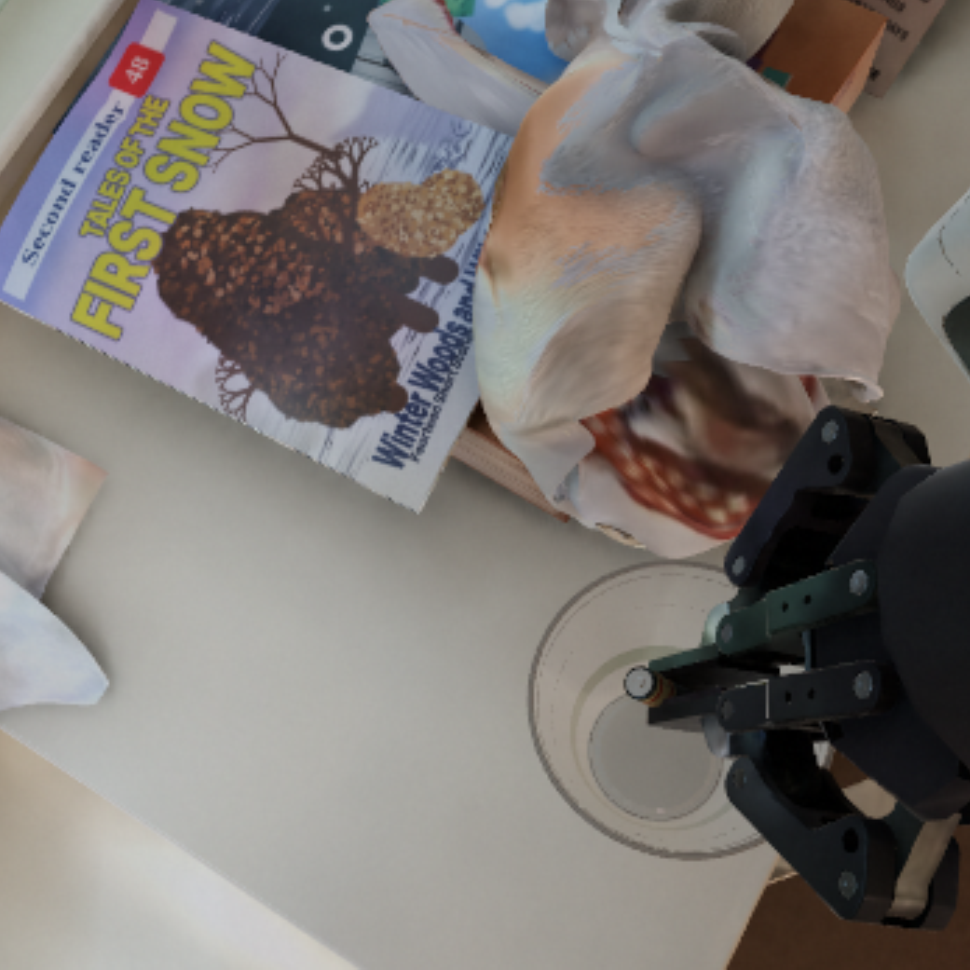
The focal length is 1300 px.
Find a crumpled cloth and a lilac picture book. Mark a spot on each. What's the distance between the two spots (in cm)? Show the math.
Crumpled cloth: pixel (705, 364), depth ≈ 48.6 cm
Lilac picture book: pixel (286, 191), depth ≈ 54.8 cm
Difference across the image ≈ 17.6 cm
Depth difference = 54.8 - 48.6 = 6.2 cm
Total distance = sqrt(difference across the image^2 + depth difference^2) = sqrt(17.6^2 + 6.2^2) = 18.7 cm
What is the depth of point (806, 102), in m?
0.453
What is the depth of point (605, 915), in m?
0.491
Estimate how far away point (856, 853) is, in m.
0.299
